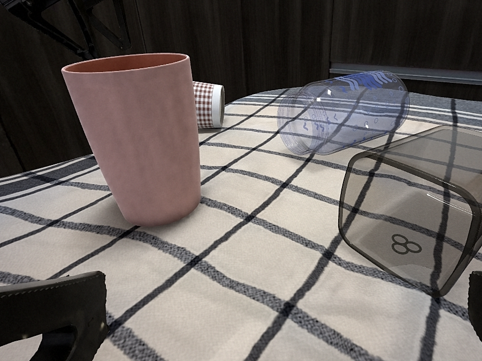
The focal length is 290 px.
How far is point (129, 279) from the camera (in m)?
0.162
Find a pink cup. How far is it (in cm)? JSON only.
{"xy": [147, 169], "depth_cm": 17.6}
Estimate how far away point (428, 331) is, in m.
0.124
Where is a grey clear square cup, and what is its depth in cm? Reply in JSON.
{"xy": [429, 178], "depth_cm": 12.6}
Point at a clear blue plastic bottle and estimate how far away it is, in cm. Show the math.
Position in the image: (384, 100)
Edge pixels: (279, 132), (407, 89)
Size in the image = sqrt((407 - 279)^2 + (132 - 89)^2) = 135 px
Actual size ≈ 12.9 cm
Distance from the camera = focal length * actual size / size in the image = 290 * 12.9 / 135 = 27.7 cm
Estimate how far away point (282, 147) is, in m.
0.315
